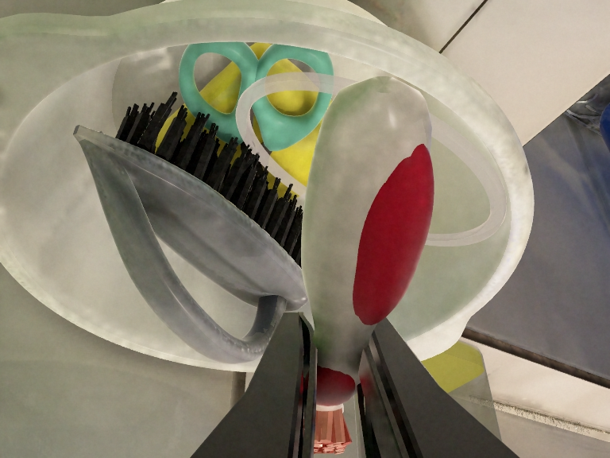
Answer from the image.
Of the surface at (543, 177) and the translucent curved strip at (459, 142), the one nearer the lens is the translucent curved strip at (459, 142).
The camera is separated from the surface at (573, 324) by 53.6 cm.
In this photo, of the grey scrub brush at (171, 193) and the surface at (382, 374), the more distant one is the grey scrub brush at (171, 193).
The depth of the surface at (316, 113) is 24.1 cm.
Ranking the surface at (361, 347) and the surface at (569, 42) by depth, the farther comes out as the surface at (569, 42).
The camera sees the surface at (25, 338) at a depth of 27.9 cm.
